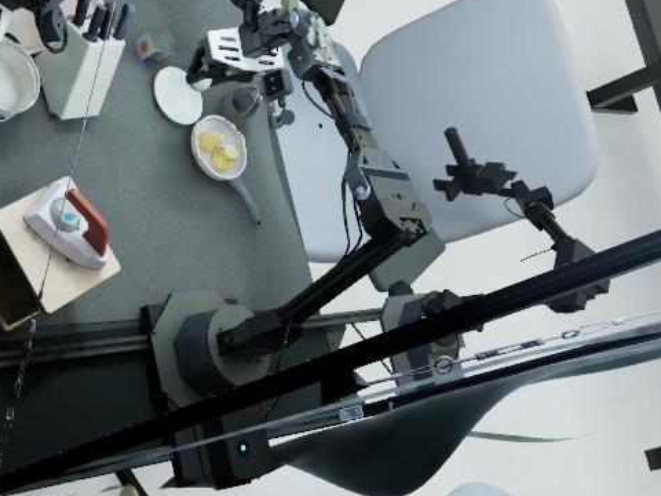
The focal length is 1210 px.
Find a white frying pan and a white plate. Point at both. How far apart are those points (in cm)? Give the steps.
White frying pan: at (227, 134), depth ≈ 204.5 cm
White plate: at (167, 86), depth ≈ 200.4 cm
Difference across the image ≈ 12.7 cm
Depth difference = 204.5 - 200.4 = 4.1 cm
Distance = sqrt(difference across the image^2 + depth difference^2) = sqrt(12.7^2 + 4.1^2) = 13.3 cm
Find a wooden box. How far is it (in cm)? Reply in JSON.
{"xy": [14, 274], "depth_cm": 159.4}
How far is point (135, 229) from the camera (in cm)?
186.6
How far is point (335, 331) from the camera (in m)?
2.09
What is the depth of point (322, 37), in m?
1.70
